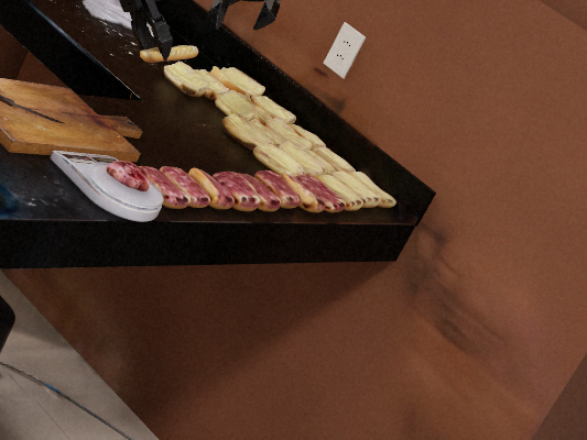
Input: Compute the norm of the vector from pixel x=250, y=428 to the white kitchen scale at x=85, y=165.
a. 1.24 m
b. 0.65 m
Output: a.
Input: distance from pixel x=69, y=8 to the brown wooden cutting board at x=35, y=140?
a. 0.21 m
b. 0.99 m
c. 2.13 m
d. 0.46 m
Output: b.
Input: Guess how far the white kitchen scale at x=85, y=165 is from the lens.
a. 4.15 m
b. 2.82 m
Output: b.
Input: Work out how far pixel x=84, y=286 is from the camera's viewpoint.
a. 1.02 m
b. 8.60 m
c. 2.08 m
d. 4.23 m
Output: d.
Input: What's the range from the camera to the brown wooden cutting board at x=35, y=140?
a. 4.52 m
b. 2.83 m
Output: b.
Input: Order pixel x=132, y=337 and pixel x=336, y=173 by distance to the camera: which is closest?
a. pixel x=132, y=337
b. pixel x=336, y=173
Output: b.
